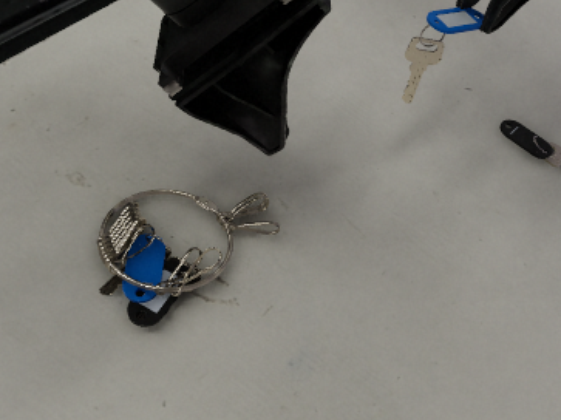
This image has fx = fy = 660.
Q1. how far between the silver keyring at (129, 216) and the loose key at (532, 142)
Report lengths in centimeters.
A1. 34.3

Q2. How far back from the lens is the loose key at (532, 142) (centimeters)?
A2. 55.6

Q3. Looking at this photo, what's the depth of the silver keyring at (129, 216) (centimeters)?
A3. 41.9

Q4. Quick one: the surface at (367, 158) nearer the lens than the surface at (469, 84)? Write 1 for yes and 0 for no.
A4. 1

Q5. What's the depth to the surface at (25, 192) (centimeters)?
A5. 43.1

